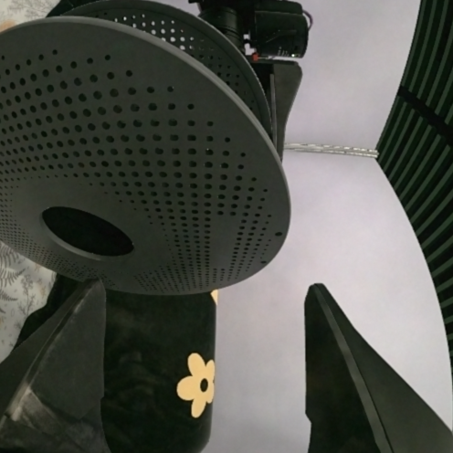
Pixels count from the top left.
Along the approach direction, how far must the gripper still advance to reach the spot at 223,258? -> 3.4 cm.
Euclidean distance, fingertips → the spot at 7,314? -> 28.7 cm.
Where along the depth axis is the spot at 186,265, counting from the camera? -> 12.4 cm.
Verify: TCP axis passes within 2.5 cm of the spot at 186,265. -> Yes.
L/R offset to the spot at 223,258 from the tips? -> Right 0.9 cm.
